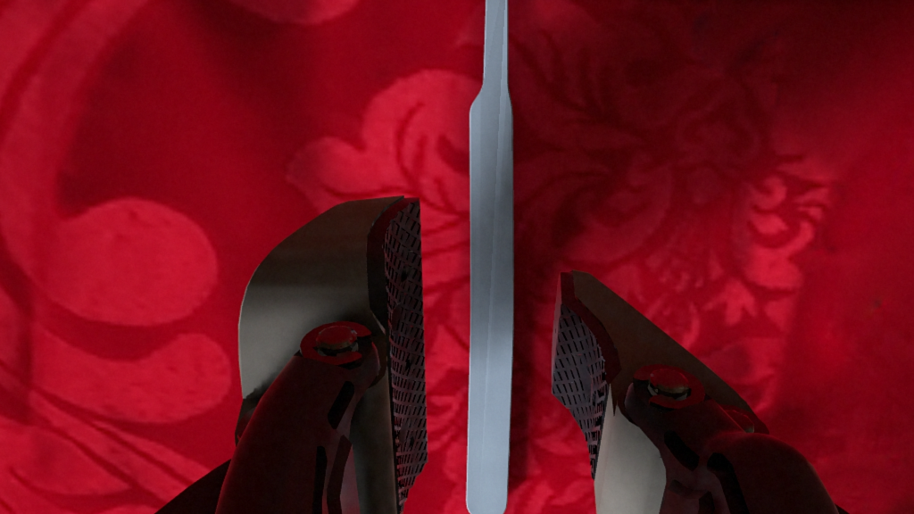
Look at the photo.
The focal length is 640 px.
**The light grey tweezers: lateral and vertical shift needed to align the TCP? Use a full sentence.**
To point right at the light grey tweezers, I need to shift 0.3 centimetres right and 1.6 centimetres up.

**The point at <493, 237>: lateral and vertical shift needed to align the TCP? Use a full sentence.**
To point right at the point at <493, 237>, I need to shift 0.1 centimetres right and 1.0 centimetres up.

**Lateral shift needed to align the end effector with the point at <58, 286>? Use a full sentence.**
The TCP must translate sideways to align with the point at <58, 286>, by 9.5 centimetres left.

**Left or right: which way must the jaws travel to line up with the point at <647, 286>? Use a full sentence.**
The point at <647, 286> lies to the gripper's right.

